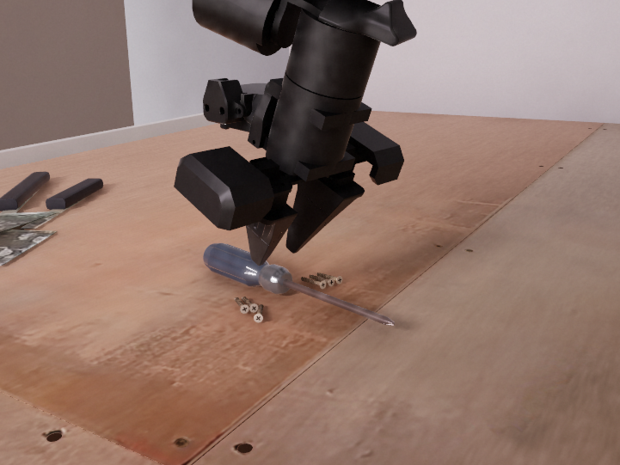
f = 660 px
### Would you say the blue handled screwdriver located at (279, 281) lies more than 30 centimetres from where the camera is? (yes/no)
Yes.

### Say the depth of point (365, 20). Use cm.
40.2

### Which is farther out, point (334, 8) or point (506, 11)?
point (506, 11)

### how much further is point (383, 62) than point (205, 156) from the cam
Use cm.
116.5

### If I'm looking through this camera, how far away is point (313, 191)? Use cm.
52.2

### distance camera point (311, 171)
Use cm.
45.4

